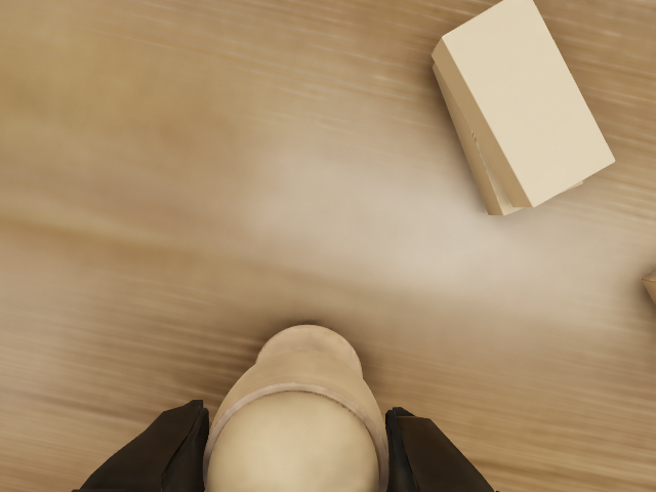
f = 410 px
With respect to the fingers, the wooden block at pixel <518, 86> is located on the right.
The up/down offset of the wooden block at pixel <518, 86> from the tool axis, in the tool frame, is 103 millimetres up.
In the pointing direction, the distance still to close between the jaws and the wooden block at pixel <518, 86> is 21 millimetres.
